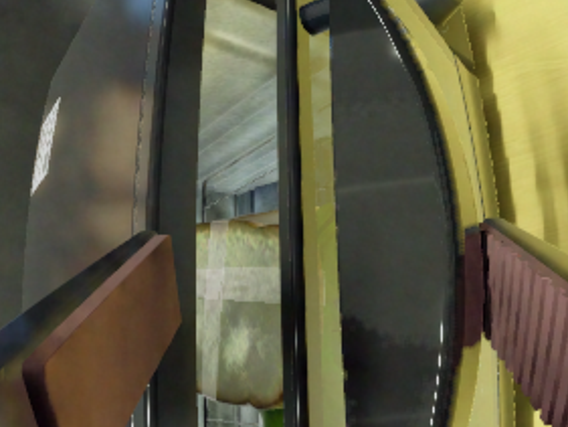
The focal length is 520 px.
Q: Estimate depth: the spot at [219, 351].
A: 27cm
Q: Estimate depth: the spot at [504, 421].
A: 21cm
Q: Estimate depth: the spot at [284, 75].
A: 11cm
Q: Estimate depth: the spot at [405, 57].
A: 10cm
